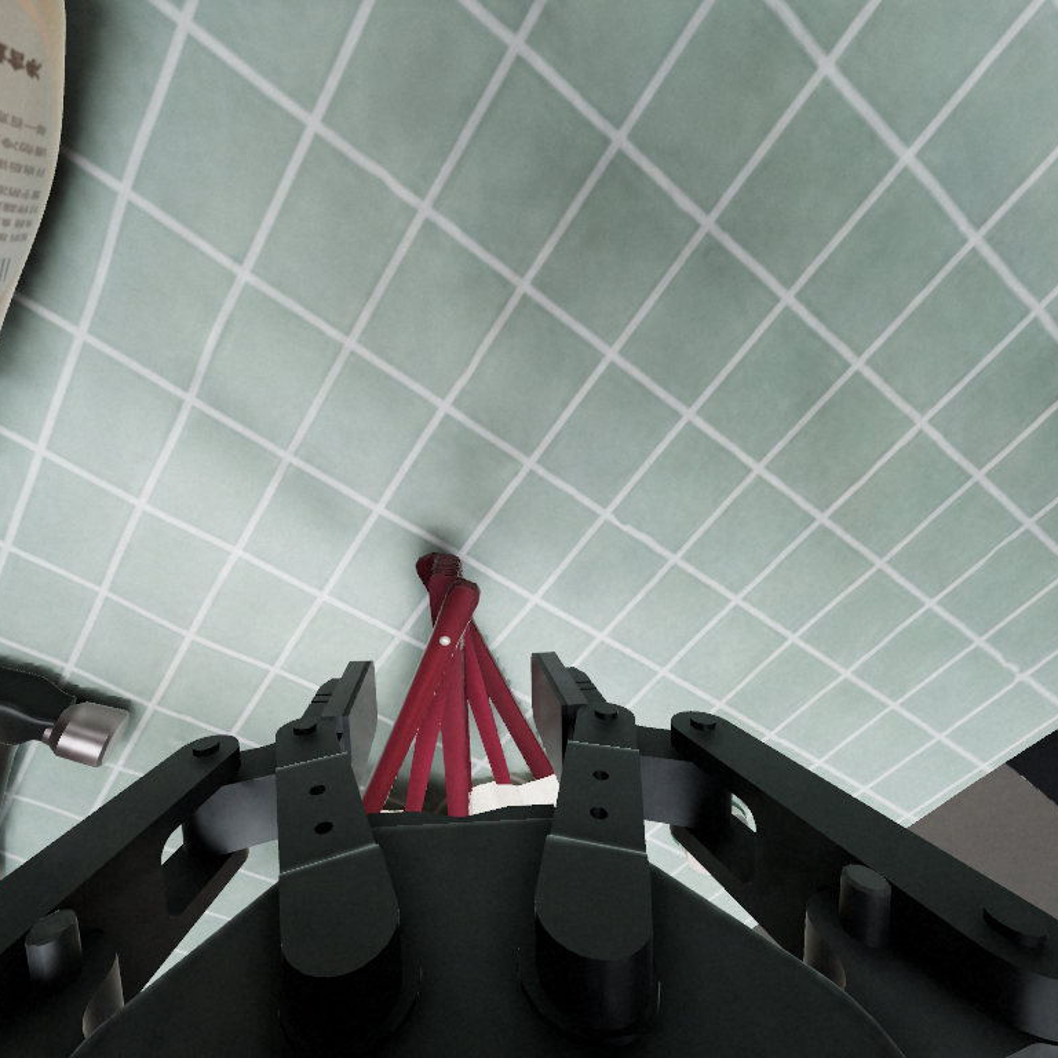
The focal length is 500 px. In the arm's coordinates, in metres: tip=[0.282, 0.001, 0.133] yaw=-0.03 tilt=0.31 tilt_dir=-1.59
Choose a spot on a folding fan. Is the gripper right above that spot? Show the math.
Folding fan: pixel (441, 686)
Where the gripper would land: (450, 618)
Gap right in the picture ≈ -0.004 m
Gap up in the picture ≈ -0.036 m
Picture right, in the arm's axes = (cos(yaw), sin(yaw)) = (cos(-0.03), sin(-0.03)) = (1.000, -0.030)
Picture up, in the arm's axes = (-sin(yaw), cos(yaw)) = (0.030, 1.000)
Move = gap right * picture right + gap up * picture up = -0.004 * (1.000, -0.030) + (-0.036) * (0.030, 1.000) = (-0.005, -0.036) m
Target = tip + move = (0.282, 0.001) + (-0.005, -0.036) = (0.277, -0.035) m
Length of the move = sqrt((-0.005)^2 + (-0.036)^2) = 0.036 m
Lined up (within 0.02 m)? 0.036 >= 0.02, so no
